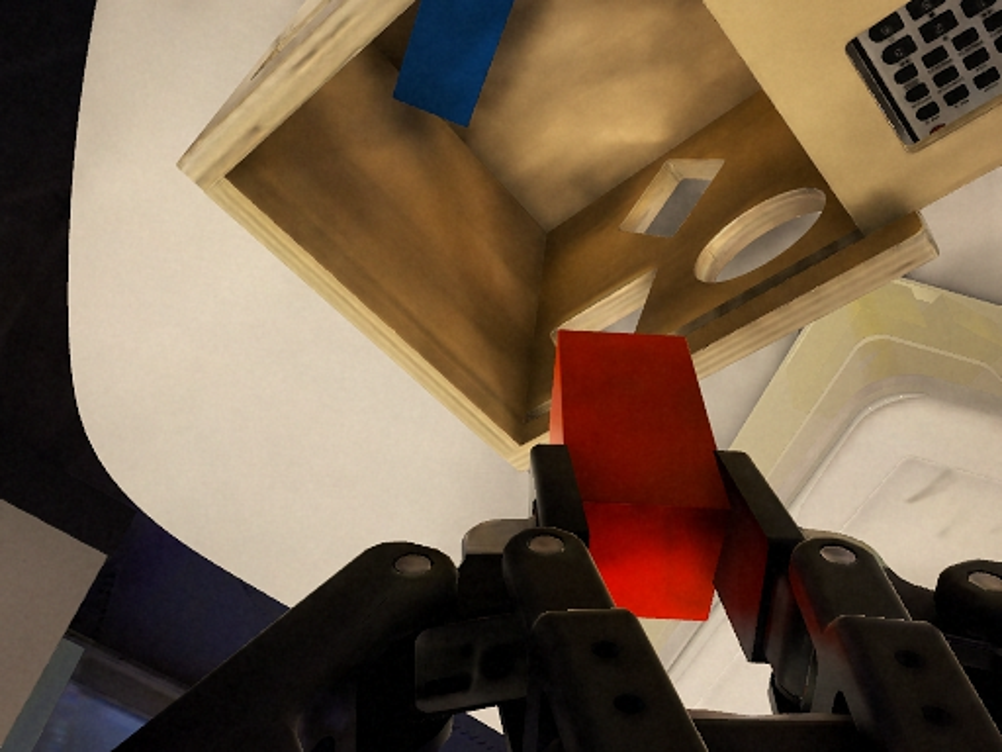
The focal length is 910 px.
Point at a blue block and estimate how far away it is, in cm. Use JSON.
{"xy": [443, 65], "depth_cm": 31.1}
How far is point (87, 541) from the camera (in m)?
1.672
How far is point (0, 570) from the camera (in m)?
1.548
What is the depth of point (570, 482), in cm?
15.1
